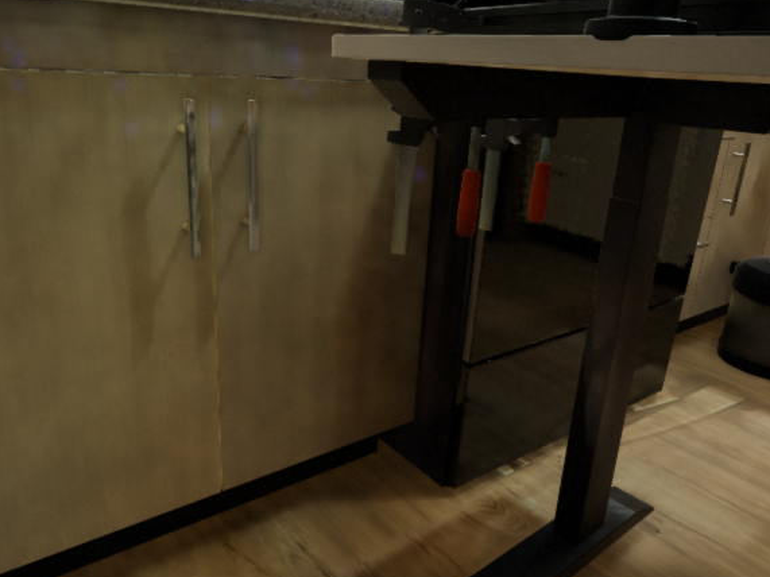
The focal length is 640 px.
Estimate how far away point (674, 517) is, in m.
1.211
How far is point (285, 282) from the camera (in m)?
0.991
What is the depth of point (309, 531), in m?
1.118
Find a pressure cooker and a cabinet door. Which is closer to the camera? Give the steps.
Pressure cooker: pixel (762, 314), depth: about 177.6 cm
Cabinet door: pixel (74, 201), depth: about 77.0 cm
Comparison: 77.0 < 177.6
Closer: cabinet door
